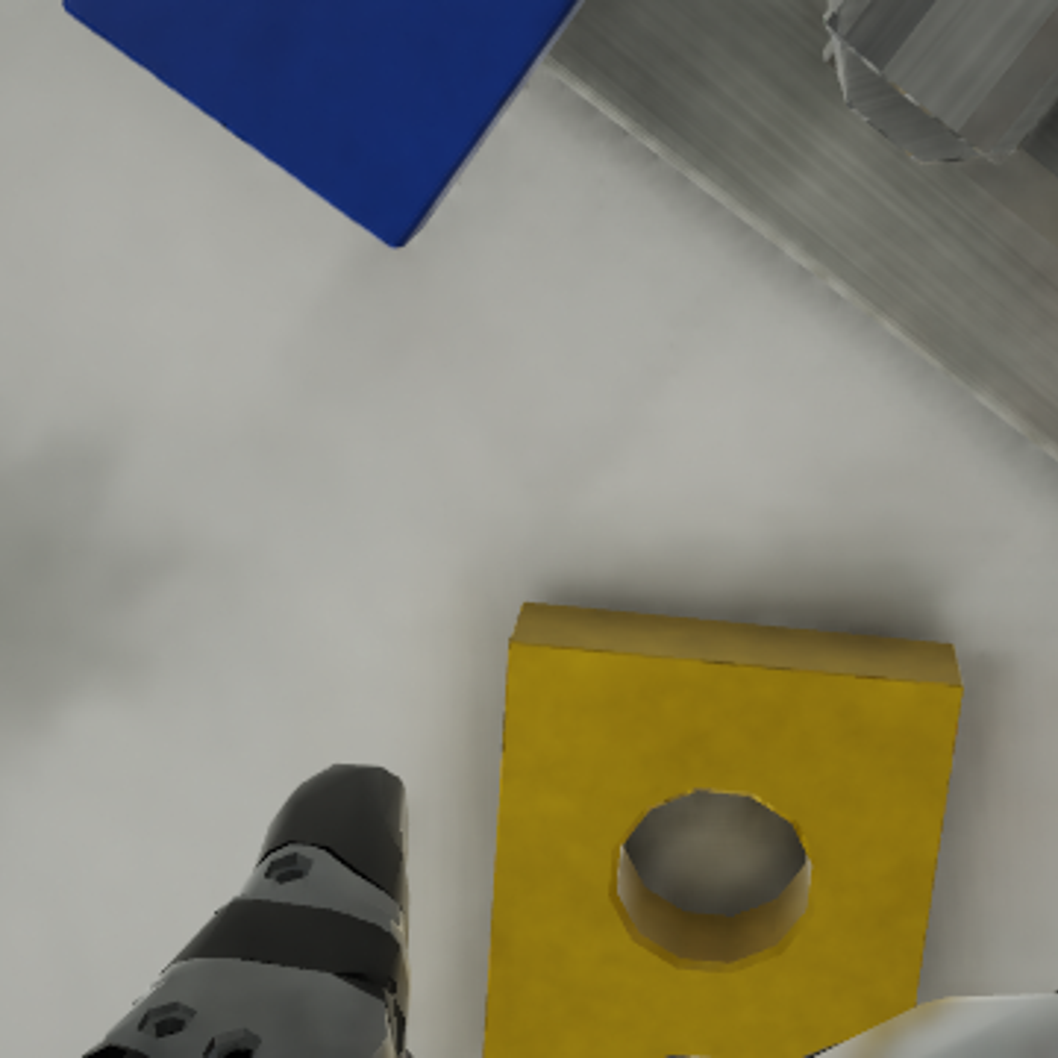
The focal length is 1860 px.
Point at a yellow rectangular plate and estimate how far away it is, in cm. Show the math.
Position in the image: (853, 712)
Endpoints: (496, 829), (936, 856)
Size in pixels = √((936 − 496)² + (856 − 829)²) = 441 px
Real size ≈ 5.8 cm
Depth = focal length × real size ÷ size in pixels = 1860 × 5.8 ÷ 441 = 24.5 cm
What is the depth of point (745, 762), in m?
0.24
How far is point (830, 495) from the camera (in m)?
0.24
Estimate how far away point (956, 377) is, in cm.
22.7
